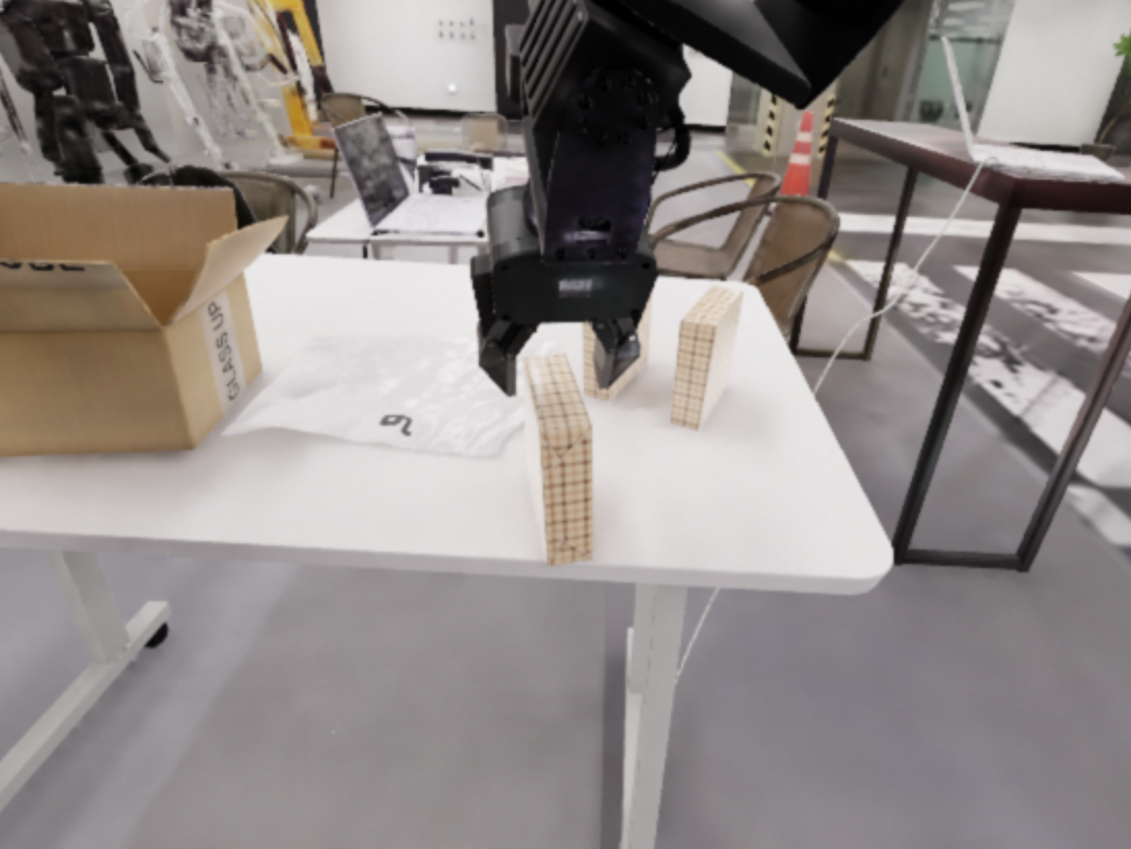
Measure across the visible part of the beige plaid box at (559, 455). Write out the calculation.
True size ≈ 13.6 cm
Edge pixels: (555, 355), (564, 563)
Apparent size = √((564 − 555)² + (563 − 355)²) = 208 px
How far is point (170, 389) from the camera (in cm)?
44.9
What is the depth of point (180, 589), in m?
1.312
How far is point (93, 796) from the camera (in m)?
0.953
